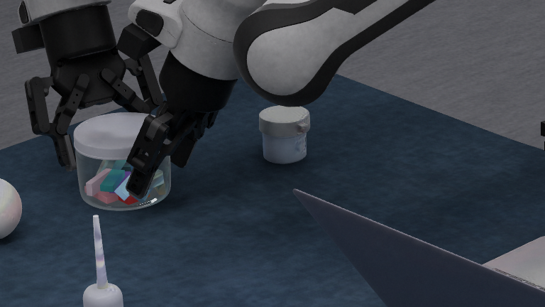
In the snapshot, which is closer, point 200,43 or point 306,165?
point 200,43

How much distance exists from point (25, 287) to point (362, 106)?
0.555 metres

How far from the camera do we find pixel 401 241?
180.7 cm

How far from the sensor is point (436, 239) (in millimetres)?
2184

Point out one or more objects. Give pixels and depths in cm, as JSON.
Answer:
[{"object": "small white squeeze bottle", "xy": [112, 293], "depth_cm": 190.1}, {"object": "small white jar", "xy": [293, 153], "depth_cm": 237.0}]

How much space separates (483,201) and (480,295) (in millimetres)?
477

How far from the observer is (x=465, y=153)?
2.380 m

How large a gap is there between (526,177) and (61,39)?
51.2 cm

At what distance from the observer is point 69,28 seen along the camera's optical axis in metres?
2.298

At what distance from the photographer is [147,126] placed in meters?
2.184

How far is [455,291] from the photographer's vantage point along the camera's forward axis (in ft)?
5.999

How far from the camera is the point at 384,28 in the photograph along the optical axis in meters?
2.004

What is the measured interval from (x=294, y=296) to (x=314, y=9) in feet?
0.909

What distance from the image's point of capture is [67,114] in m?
2.308

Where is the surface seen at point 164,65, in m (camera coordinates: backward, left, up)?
(-2.204, 0.108, 0.089)

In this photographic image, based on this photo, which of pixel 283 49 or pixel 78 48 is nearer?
pixel 283 49

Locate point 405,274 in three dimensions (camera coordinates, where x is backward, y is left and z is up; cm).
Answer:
(-188.1, -11.4, -10.4)

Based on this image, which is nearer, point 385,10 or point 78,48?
point 385,10
